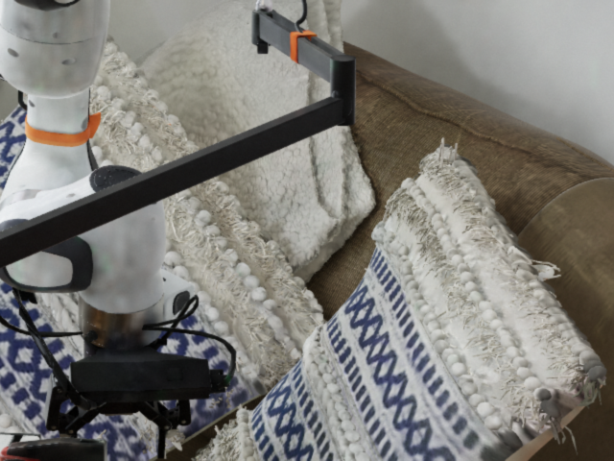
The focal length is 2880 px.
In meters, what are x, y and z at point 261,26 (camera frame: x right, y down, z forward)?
(-0.042, -0.189, 2.673)

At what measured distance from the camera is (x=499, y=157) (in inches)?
125.11

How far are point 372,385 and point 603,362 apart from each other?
232 millimetres

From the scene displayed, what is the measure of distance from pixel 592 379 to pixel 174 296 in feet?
1.66

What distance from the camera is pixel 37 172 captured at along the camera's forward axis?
292.6 cm

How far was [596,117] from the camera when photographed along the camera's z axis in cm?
340.9

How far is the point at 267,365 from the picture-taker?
10.464 ft

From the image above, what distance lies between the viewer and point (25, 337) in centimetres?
317.1

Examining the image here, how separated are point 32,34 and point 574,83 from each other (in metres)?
0.92

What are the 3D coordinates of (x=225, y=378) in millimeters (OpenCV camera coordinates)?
(-81, 148, 2883)

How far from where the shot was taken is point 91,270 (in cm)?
287.4

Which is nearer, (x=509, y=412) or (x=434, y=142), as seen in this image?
(x=509, y=412)

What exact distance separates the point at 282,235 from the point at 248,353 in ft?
0.52

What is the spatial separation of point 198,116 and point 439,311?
65.6 centimetres

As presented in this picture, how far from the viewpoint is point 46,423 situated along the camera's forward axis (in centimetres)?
300.3

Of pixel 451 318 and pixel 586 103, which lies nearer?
pixel 451 318

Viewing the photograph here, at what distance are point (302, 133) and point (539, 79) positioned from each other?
1.09 m

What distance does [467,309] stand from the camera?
9.241 feet

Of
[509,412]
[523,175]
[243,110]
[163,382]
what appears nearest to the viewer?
[509,412]

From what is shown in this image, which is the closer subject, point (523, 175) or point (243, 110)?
point (523, 175)

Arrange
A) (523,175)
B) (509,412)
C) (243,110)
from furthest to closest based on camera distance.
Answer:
(243,110) → (523,175) → (509,412)

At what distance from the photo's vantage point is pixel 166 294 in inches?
116.18

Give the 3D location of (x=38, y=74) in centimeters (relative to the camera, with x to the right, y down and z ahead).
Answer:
(-25.5, -14.8, 274.4)
